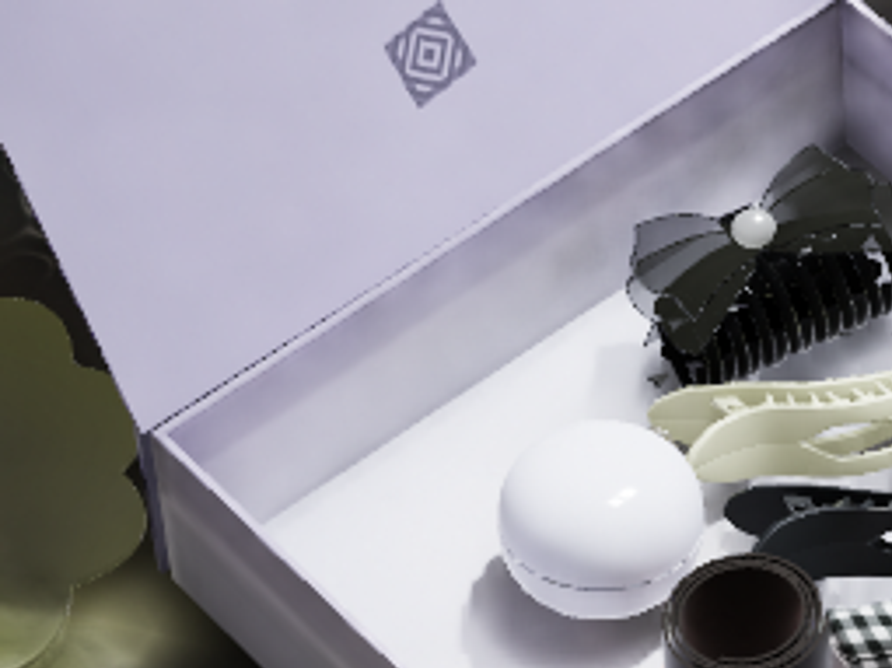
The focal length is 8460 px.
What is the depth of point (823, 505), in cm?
213.0
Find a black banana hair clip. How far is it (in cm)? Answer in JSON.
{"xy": [844, 533], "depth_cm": 211.7}
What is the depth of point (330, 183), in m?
2.113
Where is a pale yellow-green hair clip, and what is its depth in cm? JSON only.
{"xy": [732, 421], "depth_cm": 213.5}
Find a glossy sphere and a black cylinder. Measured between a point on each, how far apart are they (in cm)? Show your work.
Glossy sphere: at (571, 522), depth ~ 209.7 cm
Black cylinder: at (767, 655), depth ~ 204.0 cm
Difference across the image ~ 6.1 cm
Depth difference = 209.7 - 204.0 = 5.7 cm
Total distance = sqrt(difference across the image**2 + depth difference**2) = sqrt(6.1**2 + 5.7**2) = 8.3 cm
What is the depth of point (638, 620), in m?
2.129
